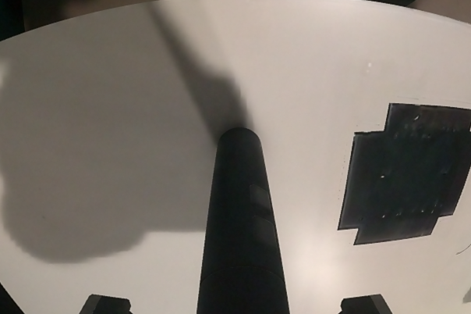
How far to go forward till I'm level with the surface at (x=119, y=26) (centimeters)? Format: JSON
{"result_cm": 12.6}
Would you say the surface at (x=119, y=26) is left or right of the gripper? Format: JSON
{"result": "left"}
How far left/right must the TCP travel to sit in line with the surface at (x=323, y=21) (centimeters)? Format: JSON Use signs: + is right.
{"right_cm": 6.1}
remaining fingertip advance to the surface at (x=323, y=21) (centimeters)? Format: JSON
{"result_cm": 12.6}
